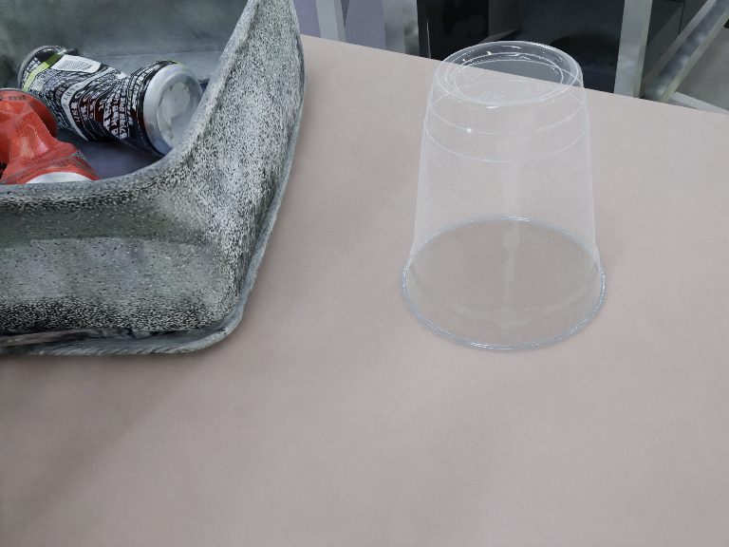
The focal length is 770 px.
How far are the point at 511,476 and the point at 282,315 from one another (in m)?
0.131

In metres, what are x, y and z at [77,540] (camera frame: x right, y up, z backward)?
(-0.103, -0.096, -0.276)

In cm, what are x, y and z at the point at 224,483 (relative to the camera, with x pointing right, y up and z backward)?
(-5.3, -7.9, -28.8)

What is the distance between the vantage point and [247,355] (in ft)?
1.110

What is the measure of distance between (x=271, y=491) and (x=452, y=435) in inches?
2.80

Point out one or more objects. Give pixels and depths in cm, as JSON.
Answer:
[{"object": "clear plastic cup", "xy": [464, 272], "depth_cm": 31.4}]

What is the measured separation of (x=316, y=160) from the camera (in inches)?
17.96

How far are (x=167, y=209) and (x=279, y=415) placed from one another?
93 millimetres

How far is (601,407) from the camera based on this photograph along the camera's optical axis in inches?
11.72

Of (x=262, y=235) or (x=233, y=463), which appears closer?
(x=233, y=463)

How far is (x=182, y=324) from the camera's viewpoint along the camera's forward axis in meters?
0.341

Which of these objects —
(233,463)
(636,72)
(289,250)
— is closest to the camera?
(233,463)

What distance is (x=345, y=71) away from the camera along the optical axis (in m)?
0.542

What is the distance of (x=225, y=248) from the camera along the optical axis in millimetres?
335

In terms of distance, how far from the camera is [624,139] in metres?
0.440

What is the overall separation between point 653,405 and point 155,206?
8.14 inches

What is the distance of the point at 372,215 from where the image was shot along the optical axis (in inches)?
16.09

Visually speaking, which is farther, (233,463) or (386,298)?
(386,298)
